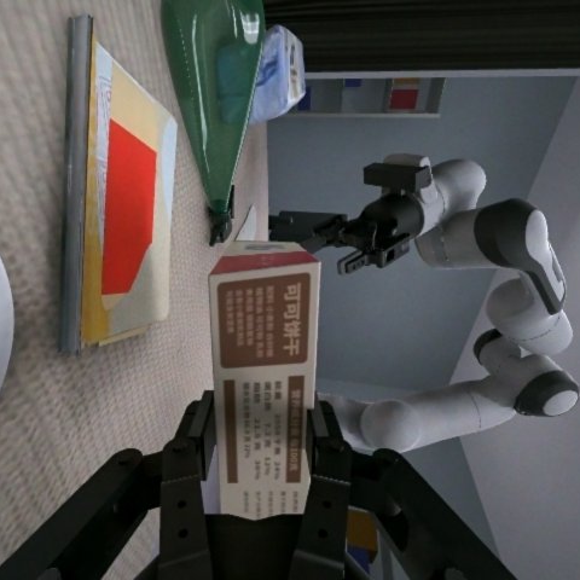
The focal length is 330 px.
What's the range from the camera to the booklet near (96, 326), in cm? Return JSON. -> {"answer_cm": 23.7}
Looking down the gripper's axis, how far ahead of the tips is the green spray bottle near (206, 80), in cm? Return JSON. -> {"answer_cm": 19.6}
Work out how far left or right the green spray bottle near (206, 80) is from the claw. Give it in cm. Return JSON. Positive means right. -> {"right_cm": -5.3}
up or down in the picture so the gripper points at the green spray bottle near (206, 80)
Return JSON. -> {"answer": "up"}
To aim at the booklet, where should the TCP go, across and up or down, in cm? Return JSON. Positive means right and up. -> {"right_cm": -12.1, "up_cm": 1.5}
